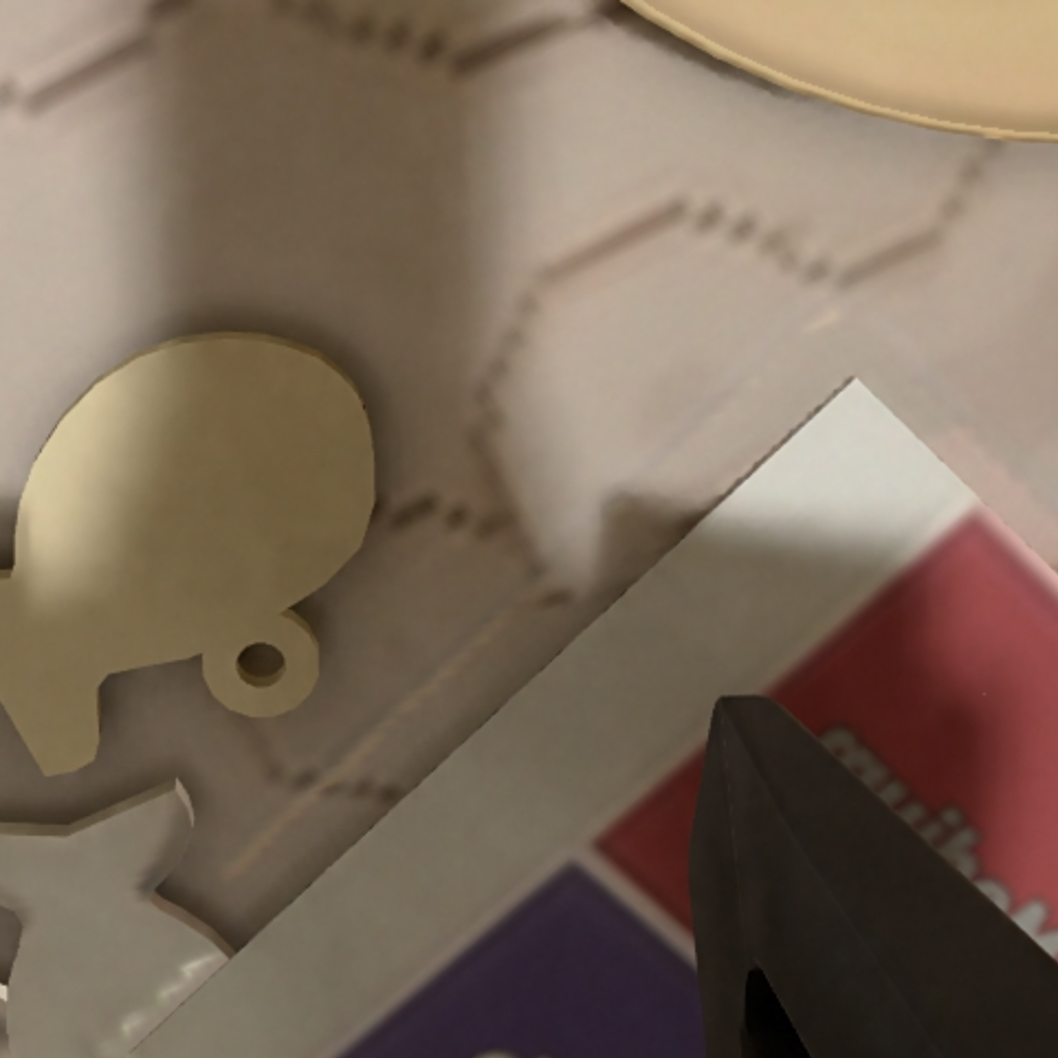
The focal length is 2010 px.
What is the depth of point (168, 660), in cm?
16.0
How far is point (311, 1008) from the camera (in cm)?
17.3
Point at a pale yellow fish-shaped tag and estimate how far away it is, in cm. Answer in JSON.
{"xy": [229, 511], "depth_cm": 15.4}
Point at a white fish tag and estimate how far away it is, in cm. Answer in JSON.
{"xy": [108, 953], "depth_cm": 17.1}
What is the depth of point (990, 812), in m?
0.165
